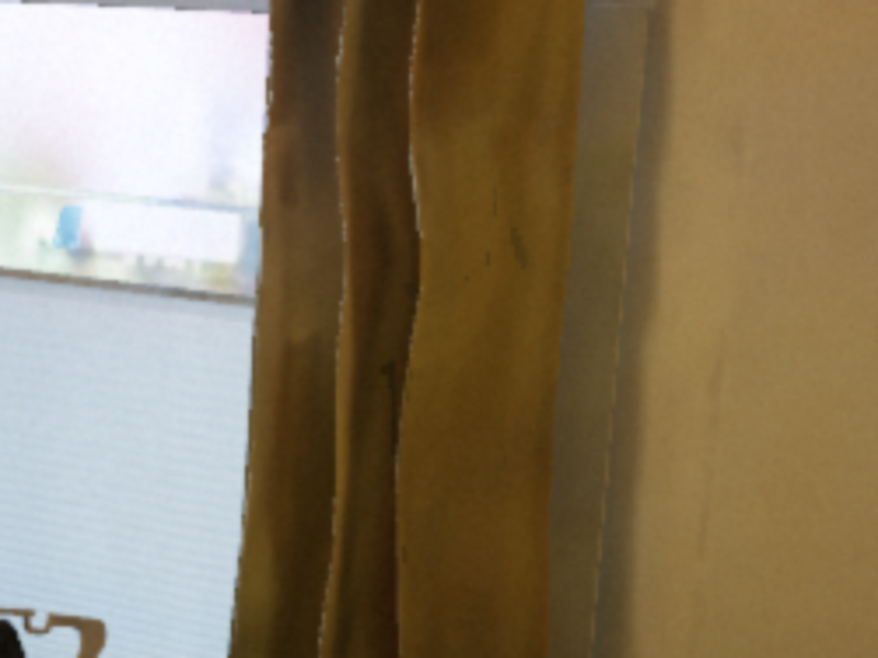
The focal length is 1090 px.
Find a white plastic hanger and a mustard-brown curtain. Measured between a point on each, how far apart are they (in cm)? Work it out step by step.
White plastic hanger: pixel (96, 631), depth ≈ 114.0 cm
Mustard-brown curtain: pixel (383, 631), depth ≈ 168.3 cm
Difference across the image ≈ 31.7 cm
Depth difference = 168.3 − 114.0 = 54.3 cm
Total distance = √(difference across the image² + depth difference²) = √(31.7² + 54.3²) = 62.9 cm
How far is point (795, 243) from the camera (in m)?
1.664
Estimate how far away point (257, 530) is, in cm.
166.6
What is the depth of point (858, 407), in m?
1.652
